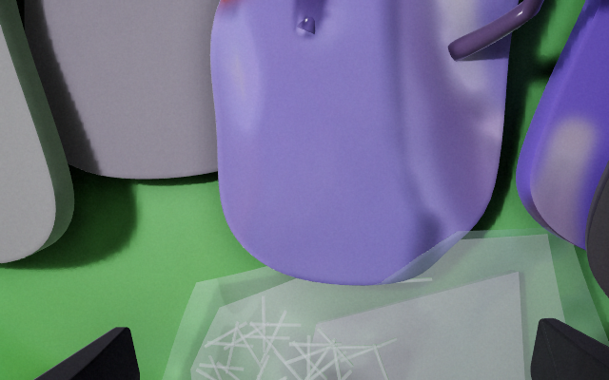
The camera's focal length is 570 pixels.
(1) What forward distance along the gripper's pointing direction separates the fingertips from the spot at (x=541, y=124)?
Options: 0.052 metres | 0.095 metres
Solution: 0.052 metres
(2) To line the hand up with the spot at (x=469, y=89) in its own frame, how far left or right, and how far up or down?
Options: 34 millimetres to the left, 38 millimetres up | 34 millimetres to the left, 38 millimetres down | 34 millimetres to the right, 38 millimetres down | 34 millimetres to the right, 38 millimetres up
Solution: 34 millimetres to the right, 38 millimetres up
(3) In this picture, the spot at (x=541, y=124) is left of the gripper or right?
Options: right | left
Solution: right
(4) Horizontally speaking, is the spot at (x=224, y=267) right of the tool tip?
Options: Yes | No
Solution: No
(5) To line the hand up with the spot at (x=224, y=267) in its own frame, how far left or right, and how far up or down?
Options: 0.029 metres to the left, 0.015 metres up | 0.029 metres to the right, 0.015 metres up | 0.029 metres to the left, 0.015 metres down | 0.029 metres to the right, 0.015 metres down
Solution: 0.029 metres to the left, 0.015 metres down
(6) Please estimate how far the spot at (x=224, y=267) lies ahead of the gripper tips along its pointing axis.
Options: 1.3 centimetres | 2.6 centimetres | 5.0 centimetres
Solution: 5.0 centimetres
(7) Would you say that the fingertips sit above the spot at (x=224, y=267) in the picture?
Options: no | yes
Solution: no
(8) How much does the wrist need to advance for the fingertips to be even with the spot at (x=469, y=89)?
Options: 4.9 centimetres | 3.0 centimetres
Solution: 4.9 centimetres
